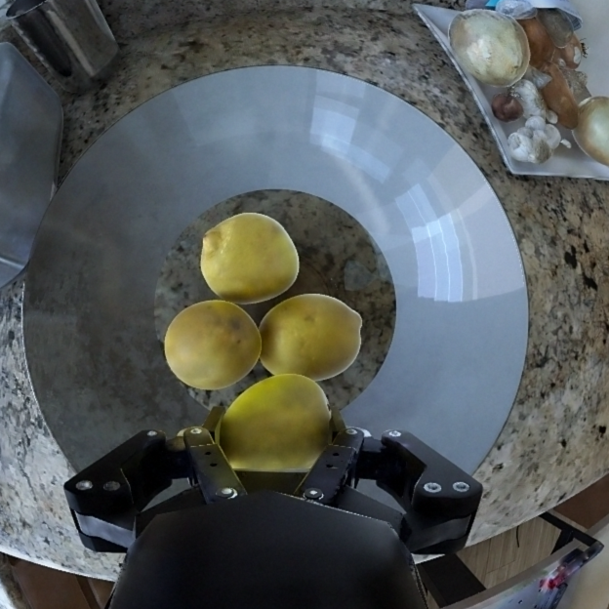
viewer distance to the steel cup seen at (73, 29): 18.9 centimeters
camera range to the yellow lemon seen at (300, 336): 18.8 centimeters
the onion seen at (507, 54) distance to camera: 21.7 centimeters
